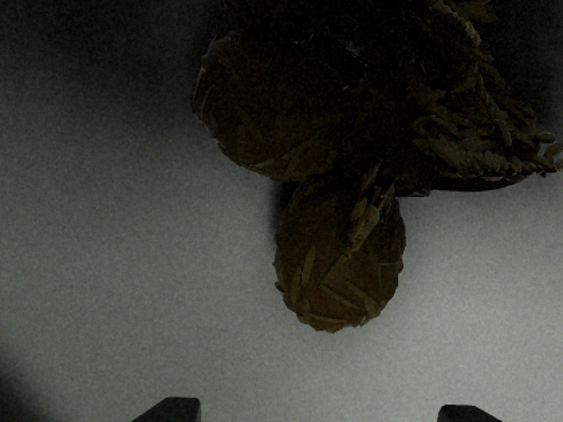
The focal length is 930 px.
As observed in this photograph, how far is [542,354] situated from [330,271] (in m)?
0.046

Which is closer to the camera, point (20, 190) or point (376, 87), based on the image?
point (376, 87)

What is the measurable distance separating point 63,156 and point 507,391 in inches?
3.62

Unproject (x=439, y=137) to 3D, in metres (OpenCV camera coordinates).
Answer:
(0.022, -0.010, 0.131)

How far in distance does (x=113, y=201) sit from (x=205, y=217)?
18 mm

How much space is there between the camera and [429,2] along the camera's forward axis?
0.122 m

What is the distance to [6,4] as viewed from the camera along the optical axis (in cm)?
16.5

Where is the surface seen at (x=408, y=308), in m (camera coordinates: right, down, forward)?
(0.023, 0.018, 0.168)

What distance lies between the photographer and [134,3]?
0.531ft

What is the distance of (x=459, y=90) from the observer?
0.138 metres

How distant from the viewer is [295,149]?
0.142 meters

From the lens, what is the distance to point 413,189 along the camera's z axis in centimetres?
14.8

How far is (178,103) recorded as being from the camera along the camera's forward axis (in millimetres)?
165

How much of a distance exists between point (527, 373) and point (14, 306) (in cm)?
9.8

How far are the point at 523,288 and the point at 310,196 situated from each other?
0.044 m

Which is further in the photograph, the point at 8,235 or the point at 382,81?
the point at 8,235

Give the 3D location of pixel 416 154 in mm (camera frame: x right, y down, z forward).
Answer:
(19, -8, 135)

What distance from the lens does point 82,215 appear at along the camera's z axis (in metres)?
0.173

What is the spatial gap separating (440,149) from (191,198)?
57 millimetres

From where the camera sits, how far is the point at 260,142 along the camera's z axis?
143 mm
